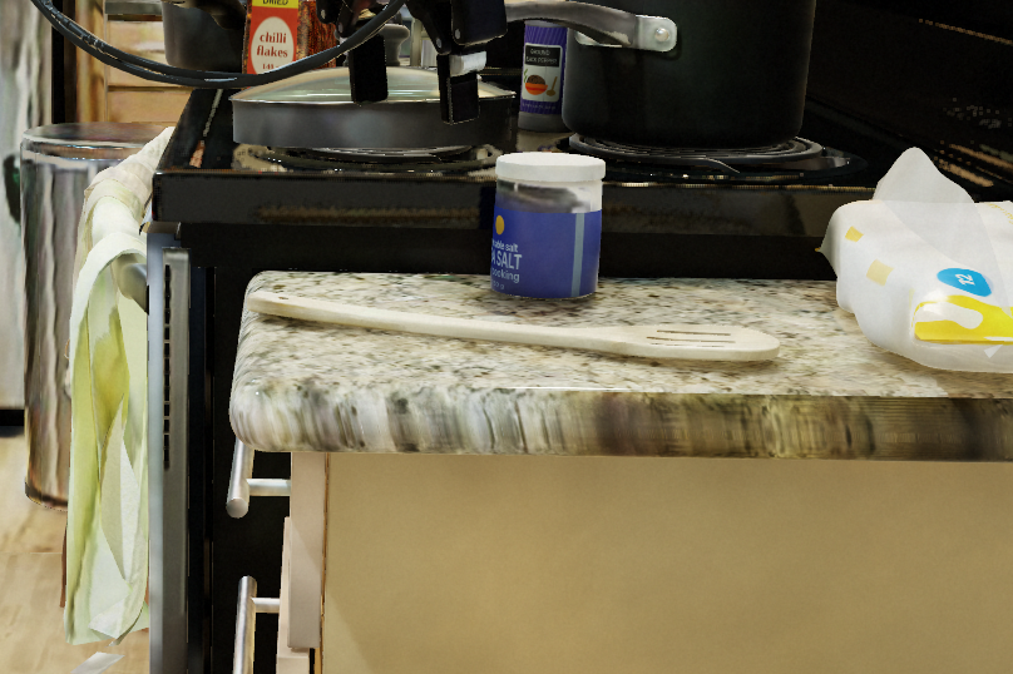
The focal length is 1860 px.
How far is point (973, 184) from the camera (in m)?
1.259
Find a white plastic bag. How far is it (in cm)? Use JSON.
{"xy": [949, 290], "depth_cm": 95.0}
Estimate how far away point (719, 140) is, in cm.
129.6
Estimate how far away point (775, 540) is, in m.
1.015
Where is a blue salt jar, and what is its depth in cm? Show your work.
Position in the image: (557, 218)
Opposite edges: (544, 299), (548, 181)
Span in pixels = √((548 − 544)² + (299 − 181)²) = 118 px
Physical span ≈ 7.1 cm
Distance from the camera = focal length × physical span / span in pixels = 1860 × 7.1 / 118 = 111.9 cm
